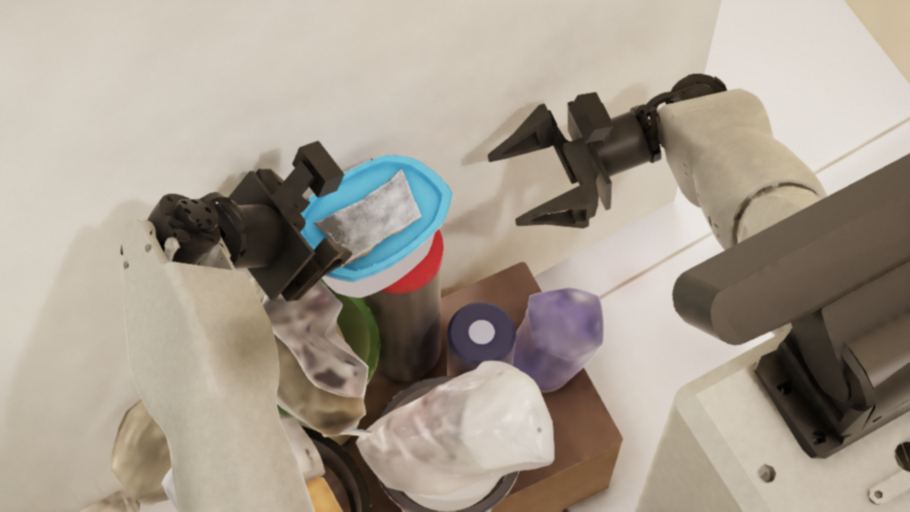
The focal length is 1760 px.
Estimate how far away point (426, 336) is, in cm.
197.3
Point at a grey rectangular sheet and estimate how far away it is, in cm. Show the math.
Position in the image: (369, 217)
Endpoints: (360, 200), (384, 239)
Apparent size = sqrt((384 - 360)^2 + (239 - 200)^2) = 46 px
Actual size ≈ 4.7 cm
Distance = focal length * actual size / apparent size = 1760 * 4.7 / 46 = 179.8 cm
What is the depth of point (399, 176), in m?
1.761
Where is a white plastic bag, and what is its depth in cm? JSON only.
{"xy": [500, 428], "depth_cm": 176.0}
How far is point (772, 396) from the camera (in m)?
0.932
